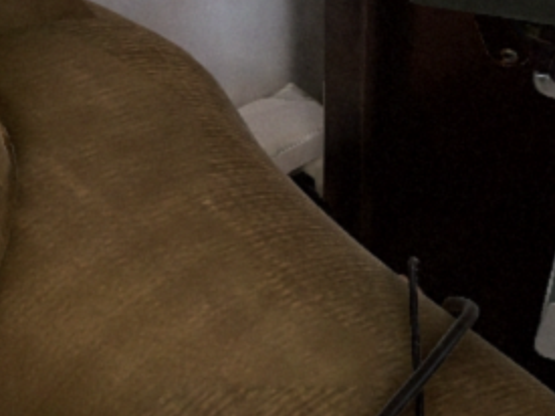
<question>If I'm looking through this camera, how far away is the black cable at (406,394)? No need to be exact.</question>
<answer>69 cm</answer>
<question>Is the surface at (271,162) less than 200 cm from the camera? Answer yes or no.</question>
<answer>Yes</answer>
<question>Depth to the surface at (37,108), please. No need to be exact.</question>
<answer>80 cm</answer>
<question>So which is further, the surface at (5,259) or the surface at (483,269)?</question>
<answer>The surface at (483,269)</answer>
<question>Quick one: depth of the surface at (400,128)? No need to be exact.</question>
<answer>124 cm</answer>
